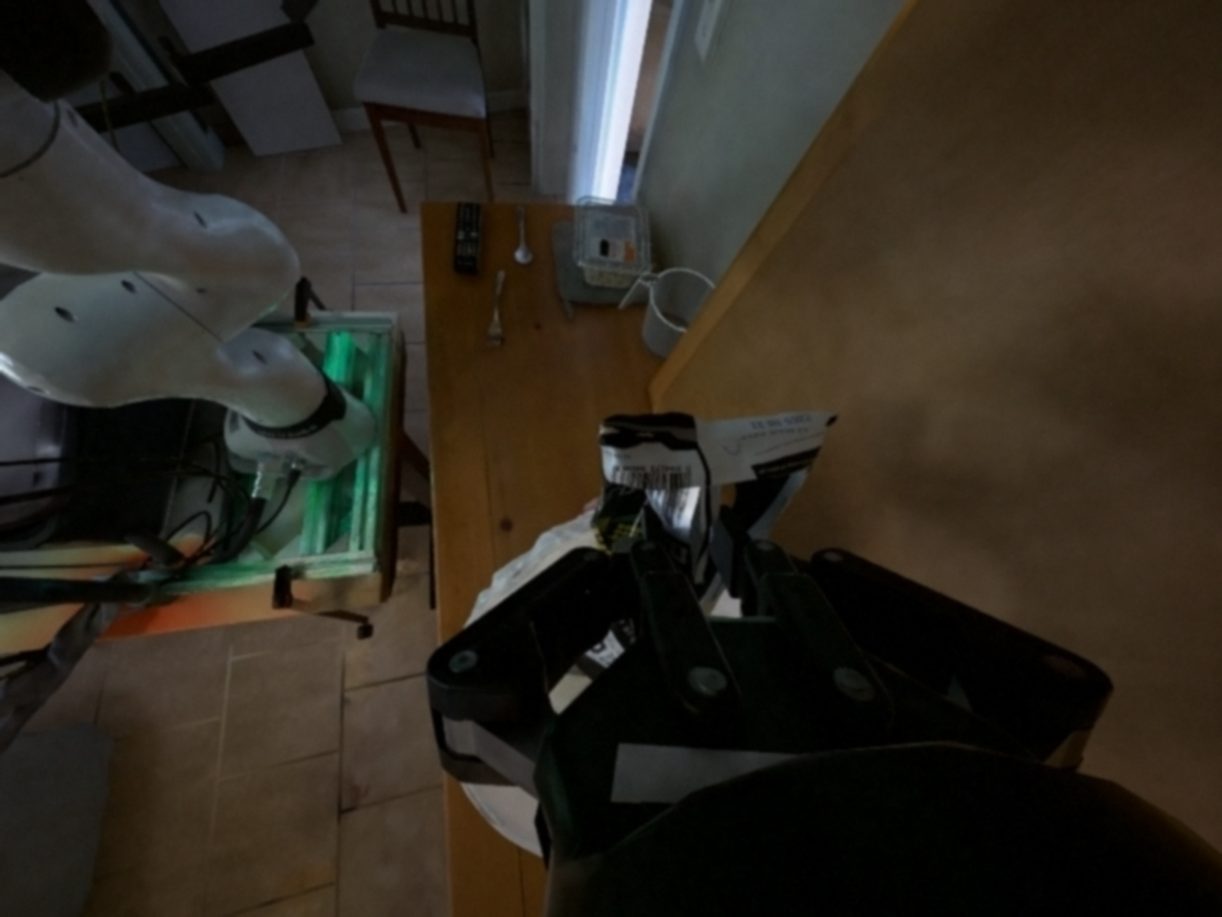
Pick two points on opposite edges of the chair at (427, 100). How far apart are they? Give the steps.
Real size ≈ 45.4 cm
Opposite edges: (366, 109), (486, 93)
Size in the image = √((486 − 366)² + (109 − 93)²) = 121 px
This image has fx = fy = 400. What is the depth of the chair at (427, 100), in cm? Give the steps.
Distance = focal length × real size / size in the image = 400 × 45.4 / 121 = 150.1 cm
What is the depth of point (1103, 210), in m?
0.20
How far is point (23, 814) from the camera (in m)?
0.90
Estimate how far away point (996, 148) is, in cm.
23.2
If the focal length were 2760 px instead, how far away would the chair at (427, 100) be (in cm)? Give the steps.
Distance = focal length × real size / size in the image = 2760 × 45.4 / 121 = 1035.6 cm
